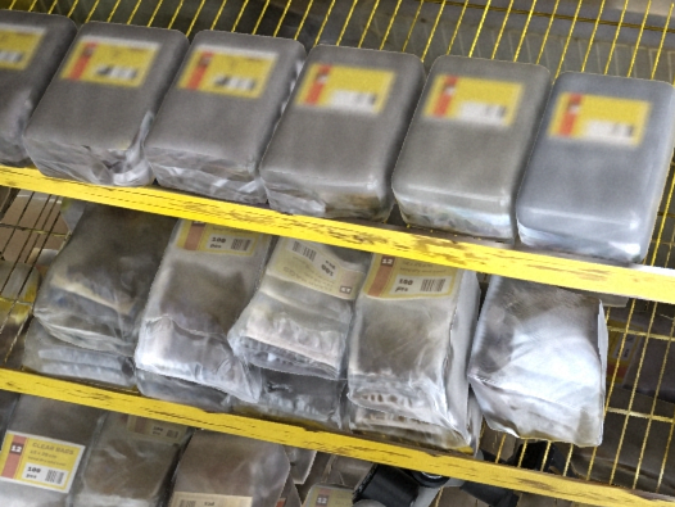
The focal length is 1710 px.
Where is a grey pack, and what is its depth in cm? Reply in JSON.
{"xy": [621, 162], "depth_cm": 165.3}
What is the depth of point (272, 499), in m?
2.05
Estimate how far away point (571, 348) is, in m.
1.84
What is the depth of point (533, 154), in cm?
167.7
